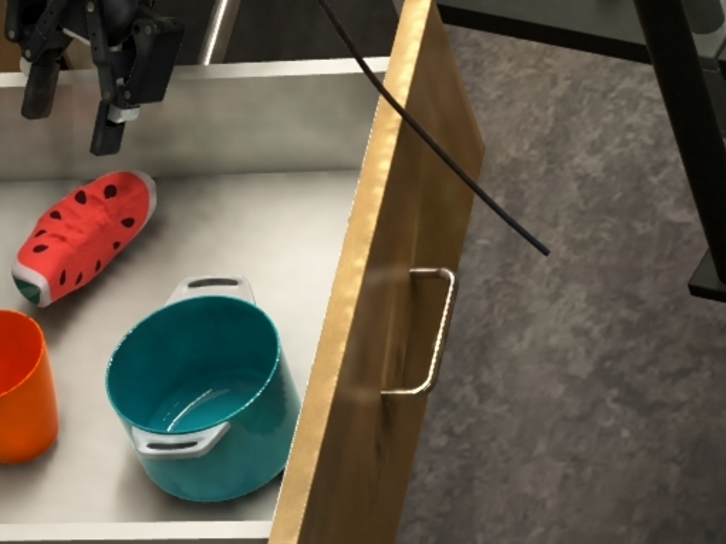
In the actual world, the point at 462,291 is how far from the watermelon plush toy near 91,235, in m? -> 0.99 meters
The point at 90,138 is how far from the teal pot near 235,385, in m? -> 0.24 meters
Estimate the true distance between the point at 505,540 and the orange cup near 13,378. Answer in m. -> 0.87 meters
Find out if the watermelon plush toy near 91,235 is farther than 1.4 meters from the camera
Answer yes or no. -> yes
Please determine how far apart the point at 530,499 and the point at 37,433 are. Answer in m. -> 0.92 meters
I need to know which of the orange cup near 13,378 and the point at 462,291 is farther from the camera. -> the point at 462,291
I want to know how far the point at 617,391 is from the point at 198,182. Answer in m. -> 0.83 meters
Compared with the point at 530,499, is the point at 37,433 closer to the camera? Answer yes or no. -> yes
